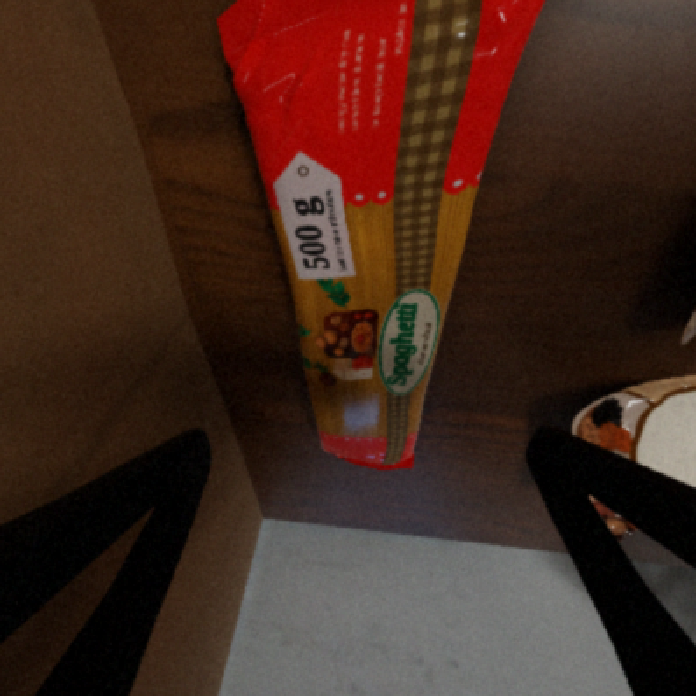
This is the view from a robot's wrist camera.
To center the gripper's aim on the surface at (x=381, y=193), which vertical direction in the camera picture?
up

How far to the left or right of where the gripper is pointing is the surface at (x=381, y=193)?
6 mm to the right

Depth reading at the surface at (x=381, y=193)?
105 mm

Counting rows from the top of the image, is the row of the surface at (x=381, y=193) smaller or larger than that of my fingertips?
smaller

